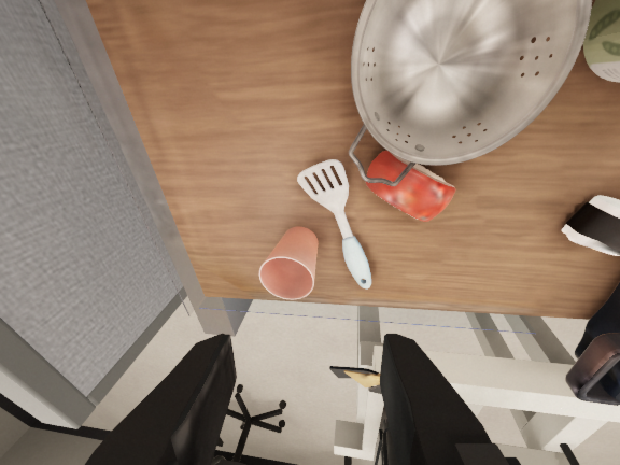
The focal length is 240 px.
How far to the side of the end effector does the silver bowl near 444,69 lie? 75 mm to the right
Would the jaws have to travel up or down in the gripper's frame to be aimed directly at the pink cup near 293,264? down
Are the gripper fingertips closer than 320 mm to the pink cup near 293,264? yes
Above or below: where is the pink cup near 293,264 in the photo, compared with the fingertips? above
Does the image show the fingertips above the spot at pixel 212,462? yes
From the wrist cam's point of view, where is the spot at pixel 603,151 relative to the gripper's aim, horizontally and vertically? 183 mm to the right and 74 mm up
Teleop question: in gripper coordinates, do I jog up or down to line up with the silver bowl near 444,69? up
